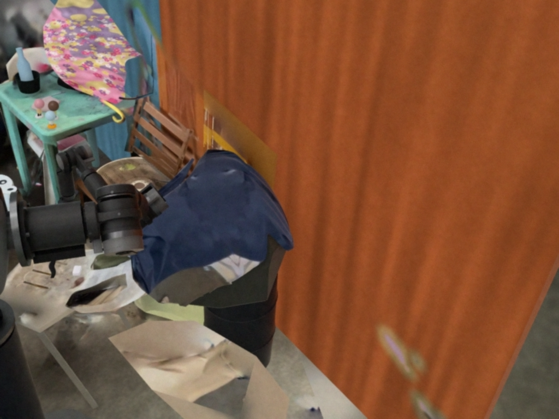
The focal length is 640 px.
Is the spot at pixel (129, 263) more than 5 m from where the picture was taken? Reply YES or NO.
NO
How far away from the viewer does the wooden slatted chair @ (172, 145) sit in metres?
2.72
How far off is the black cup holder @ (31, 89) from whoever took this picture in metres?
2.90
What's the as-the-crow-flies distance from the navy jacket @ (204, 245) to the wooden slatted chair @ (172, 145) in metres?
0.87
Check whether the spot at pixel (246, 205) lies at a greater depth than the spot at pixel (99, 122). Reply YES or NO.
NO
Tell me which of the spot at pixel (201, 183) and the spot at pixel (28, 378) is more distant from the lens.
spot at pixel (201, 183)
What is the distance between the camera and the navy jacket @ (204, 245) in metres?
1.97
